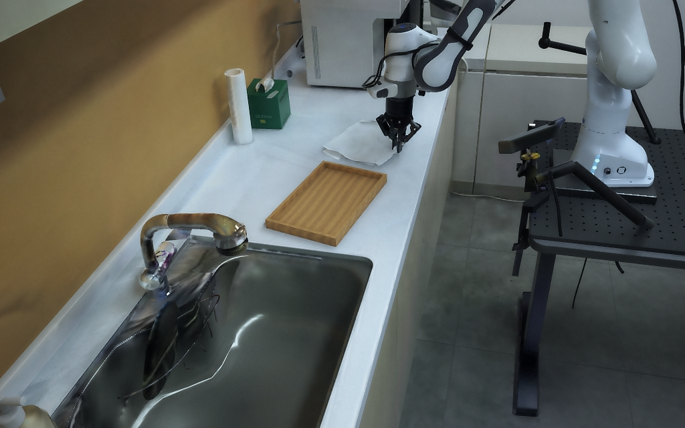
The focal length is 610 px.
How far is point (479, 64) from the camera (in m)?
2.635
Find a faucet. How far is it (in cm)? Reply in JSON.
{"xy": [152, 275], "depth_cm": 124.9}
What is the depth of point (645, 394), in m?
2.047
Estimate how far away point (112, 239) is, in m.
1.348
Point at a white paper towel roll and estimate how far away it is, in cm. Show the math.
Pixel: (240, 134)
Edges: (233, 68), (244, 144)
Apparent size = √((244 - 233)² + (144 - 68)²) = 77 px
Real size ≈ 22.3 cm
Distance = focal length · real size / apparent size = 610 · 22.3 / 77 = 176.7 cm
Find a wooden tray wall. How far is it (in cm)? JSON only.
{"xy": [298, 229], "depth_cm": 142.6}
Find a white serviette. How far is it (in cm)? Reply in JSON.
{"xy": [367, 150], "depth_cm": 173.6}
